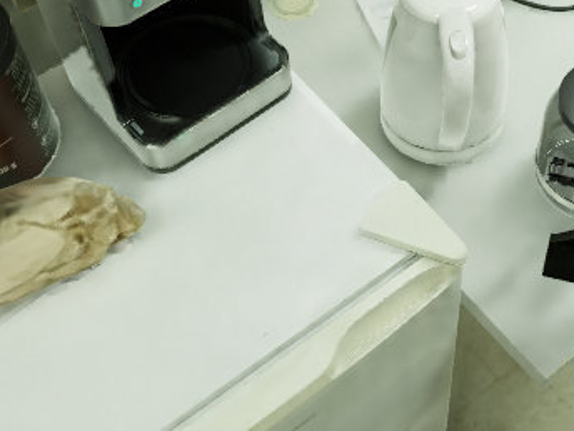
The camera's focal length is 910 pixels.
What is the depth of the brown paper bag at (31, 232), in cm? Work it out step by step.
True size ≈ 11.5 cm
Edge pixels: (5, 187), (61, 283)
Size in the image = √((61 - 5)² + (283 - 187)²) = 111 px
Distance from the camera = focal length × true size / size in the image = 910 × 11.5 / 111 = 94.3 cm
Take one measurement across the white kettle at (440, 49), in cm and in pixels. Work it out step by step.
True size ≈ 14.7 cm
Edge pixels: (384, 45), (508, 55)
Size in the image = √((508 - 384)² + (55 - 45)²) = 124 px
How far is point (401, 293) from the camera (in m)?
0.923
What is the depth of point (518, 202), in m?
1.127
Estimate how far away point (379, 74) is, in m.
1.257
